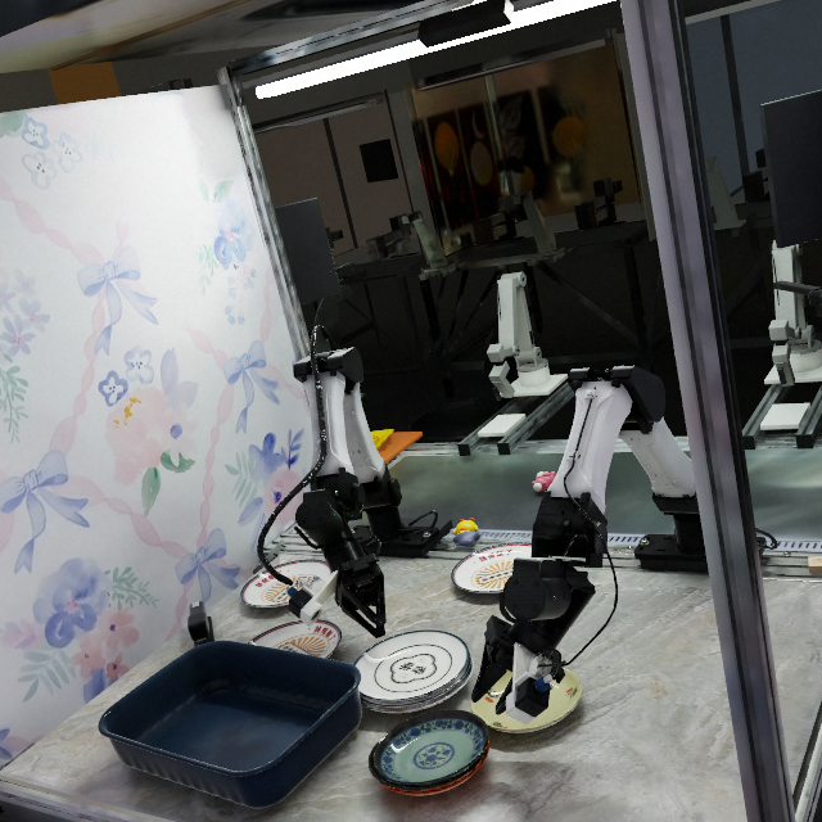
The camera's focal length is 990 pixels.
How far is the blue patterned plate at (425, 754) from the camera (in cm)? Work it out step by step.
True size ≈ 15.1 cm
Opposite edges: (375, 766), (489, 728)
Apparent size = √((489 - 375)² + (766 - 728)²) = 120 px
Depth = focal length × true size / apparent size = 990 × 15.1 / 120 = 124.6 cm
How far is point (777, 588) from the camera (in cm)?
147.8
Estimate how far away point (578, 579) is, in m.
1.20
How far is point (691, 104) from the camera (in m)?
0.63
